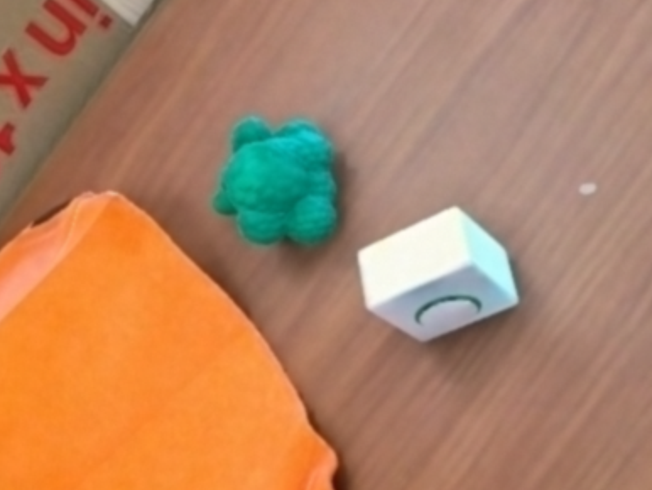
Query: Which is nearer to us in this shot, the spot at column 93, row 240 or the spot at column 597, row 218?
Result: the spot at column 597, row 218
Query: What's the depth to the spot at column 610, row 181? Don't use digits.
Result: twenty-nine centimetres
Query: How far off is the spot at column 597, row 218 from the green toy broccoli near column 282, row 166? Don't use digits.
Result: eleven centimetres
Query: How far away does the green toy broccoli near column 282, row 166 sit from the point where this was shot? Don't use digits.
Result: thirty-three centimetres
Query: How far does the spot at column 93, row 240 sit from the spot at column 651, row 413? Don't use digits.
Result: twenty-two centimetres
